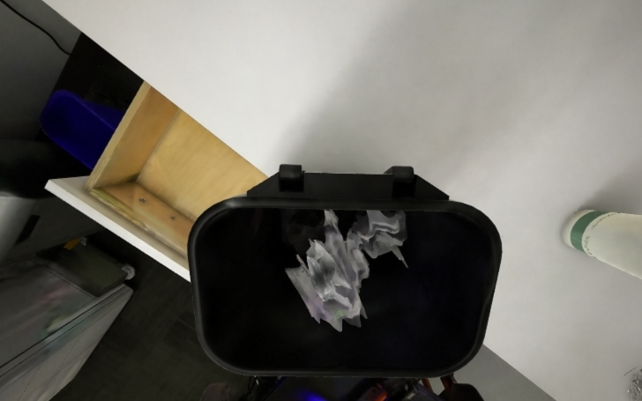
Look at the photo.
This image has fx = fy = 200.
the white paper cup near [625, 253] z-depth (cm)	22.6
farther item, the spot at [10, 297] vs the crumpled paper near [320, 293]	spot at [10, 297]
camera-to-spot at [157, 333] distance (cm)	133.8
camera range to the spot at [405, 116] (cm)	25.9
